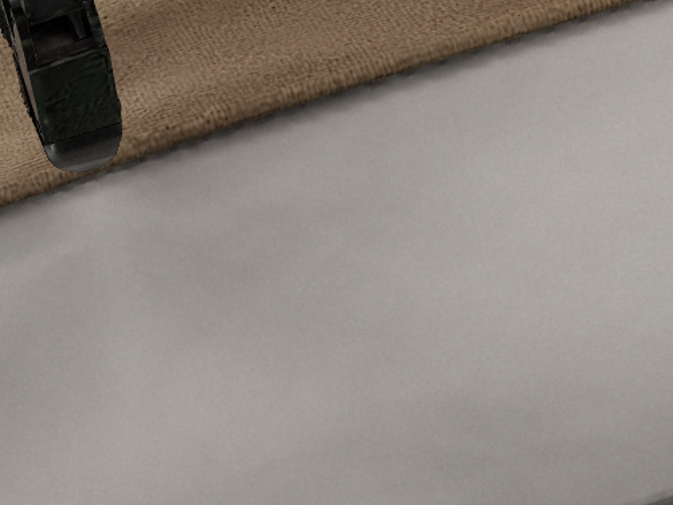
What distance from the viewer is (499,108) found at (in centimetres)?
108.4

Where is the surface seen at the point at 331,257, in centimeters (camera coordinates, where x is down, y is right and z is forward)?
(0.2, -0.2, 103.3)

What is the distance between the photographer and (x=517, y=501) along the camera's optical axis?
3.029 feet

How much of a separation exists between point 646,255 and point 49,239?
0.211 m

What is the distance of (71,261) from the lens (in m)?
1.055

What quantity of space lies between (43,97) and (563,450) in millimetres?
206

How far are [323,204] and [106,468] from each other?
141 millimetres

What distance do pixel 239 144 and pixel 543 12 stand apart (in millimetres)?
121

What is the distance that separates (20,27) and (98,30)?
0.084 ft

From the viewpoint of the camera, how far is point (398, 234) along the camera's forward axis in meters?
1.036

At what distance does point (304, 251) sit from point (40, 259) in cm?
9.4

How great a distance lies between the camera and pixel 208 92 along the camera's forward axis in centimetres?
110.5

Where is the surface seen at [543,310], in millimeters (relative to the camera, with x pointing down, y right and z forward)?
(19, 67, 992)

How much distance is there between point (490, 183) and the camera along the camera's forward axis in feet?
3.446

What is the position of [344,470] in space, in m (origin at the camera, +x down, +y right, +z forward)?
(0.067, 0.002, 0.947)

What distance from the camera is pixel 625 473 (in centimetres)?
92.5

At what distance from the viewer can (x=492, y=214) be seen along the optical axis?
103.7cm

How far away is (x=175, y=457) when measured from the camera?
3.165 feet
